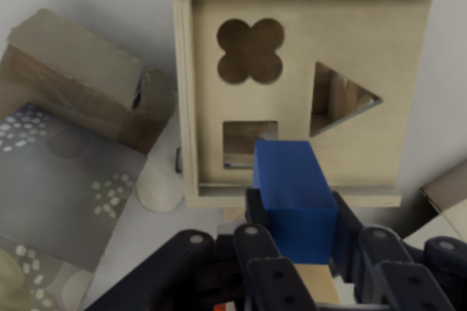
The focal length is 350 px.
<question>Which vertical adjustment, up or down in the camera picture, aims the jaws straight at the wooden toy box at 310,73?</question>
<answer>up</answer>
<question>The gripper needs to line up with the brown cardboard box at 66,55; what side-to-side move does that take (cm)? A rough figure will do. Count right as positive.</question>
<answer>-16</answer>
<question>Compute the displacement from the fingertips to the grey box at 14,222 in the end-effector frame. Report lengths in cm. A rough figure will do. Use signs: + is right and up and forward.</question>
<answer>-15, -2, 3</answer>
<question>what's the side-to-side gap from the fingers to the wooden toy box at 310,73
Report lengths in cm. A rough figure will do. Use signs: + is right.</question>
<answer>2</answer>
